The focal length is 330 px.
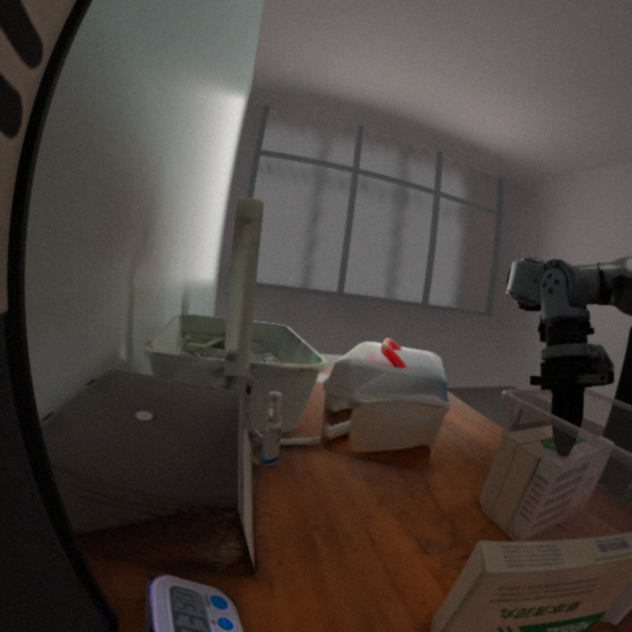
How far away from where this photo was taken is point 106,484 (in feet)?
0.573

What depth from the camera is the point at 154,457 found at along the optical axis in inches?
8.86

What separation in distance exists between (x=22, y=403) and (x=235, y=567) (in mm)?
214

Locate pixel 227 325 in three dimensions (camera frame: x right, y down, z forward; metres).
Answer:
(-0.115, 0.012, 0.417)

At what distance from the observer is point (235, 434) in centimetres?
30.8

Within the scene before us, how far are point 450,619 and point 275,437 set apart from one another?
300 millimetres

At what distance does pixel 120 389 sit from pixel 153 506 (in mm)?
181

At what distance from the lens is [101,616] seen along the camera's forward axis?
115 mm

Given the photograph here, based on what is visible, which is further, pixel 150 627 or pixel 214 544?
pixel 214 544

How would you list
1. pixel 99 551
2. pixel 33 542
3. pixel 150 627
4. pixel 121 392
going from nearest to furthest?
pixel 33 542
pixel 150 627
pixel 99 551
pixel 121 392

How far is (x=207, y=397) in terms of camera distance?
379 millimetres

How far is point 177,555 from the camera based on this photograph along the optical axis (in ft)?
0.655

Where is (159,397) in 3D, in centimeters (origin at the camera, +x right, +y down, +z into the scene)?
(-17.8, 9.3, 33.7)

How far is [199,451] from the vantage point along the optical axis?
0.257 metres

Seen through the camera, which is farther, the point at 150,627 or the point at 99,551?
the point at 99,551

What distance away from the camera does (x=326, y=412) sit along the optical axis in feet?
1.496

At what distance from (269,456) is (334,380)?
137 millimetres
